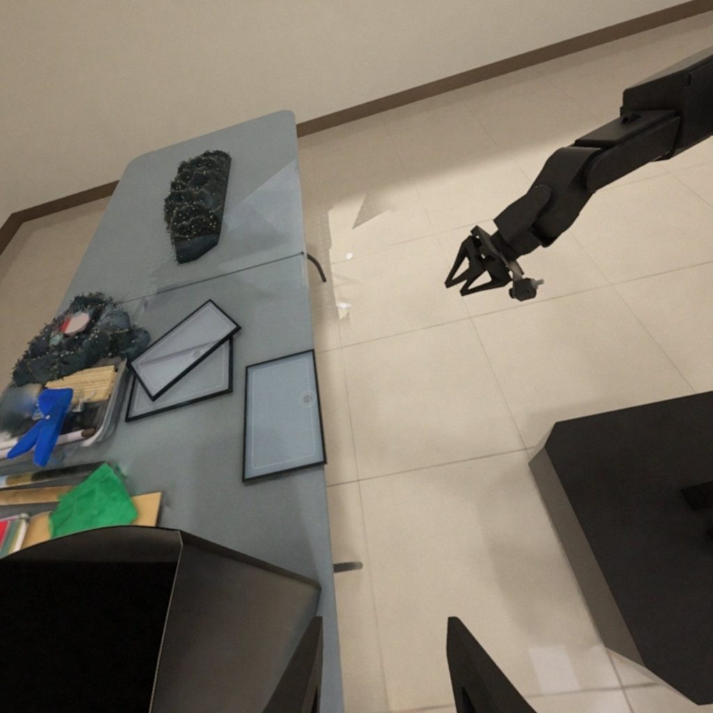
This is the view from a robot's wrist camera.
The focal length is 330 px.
How far is the surface at 700,629 from me, looking through this camera?
a) 370 mm b) 707 mm
-> b)
What's the distance between the black-framed rectangular panel at 287,436 and the tray at 106,420?
a) 380 mm b) 606 mm
-> a)
How much distance separates the camera from the black-framed rectangular panel at 287,436?
a) 585 mm b) 129 mm c) 353 mm d) 213 mm
-> a)
Which one's further back, the surface at 542,446 or the surface at 276,473?
a) the surface at 276,473 b) the surface at 542,446
-> b)
The tray at 106,420 — depth?
a) 1841 mm b) 1095 mm c) 651 mm
-> c)
Work out how far the surface at 707,81 is from the camera's viewpoint.
a) 425 mm b) 272 mm
-> a)
